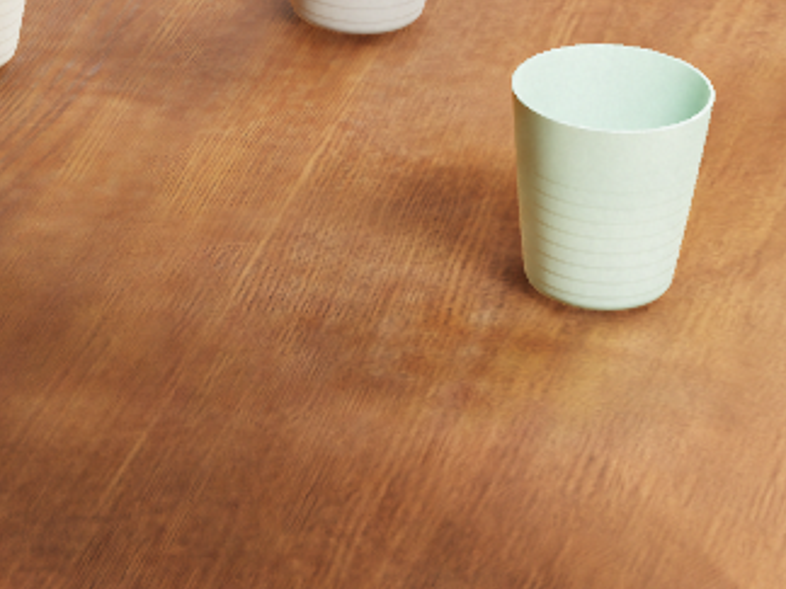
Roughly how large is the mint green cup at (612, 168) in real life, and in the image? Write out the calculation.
Physical size ≈ 10.4 cm
Endpoints: (612, 46), (612, 310)
Apparent size = 310 - 46 = 264 px
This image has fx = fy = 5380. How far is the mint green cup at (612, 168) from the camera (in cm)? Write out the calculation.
Distance from the camera = focal length · physical size / apparent size = 5380 · 10.4 / 264 = 211.9 cm
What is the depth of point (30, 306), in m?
2.05
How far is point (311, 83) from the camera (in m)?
2.23
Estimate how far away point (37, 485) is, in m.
1.93
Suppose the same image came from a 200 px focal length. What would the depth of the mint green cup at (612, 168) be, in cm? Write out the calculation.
Distance from the camera = focal length · physical size / apparent size = 200 · 10.4 / 264 = 7.9 cm
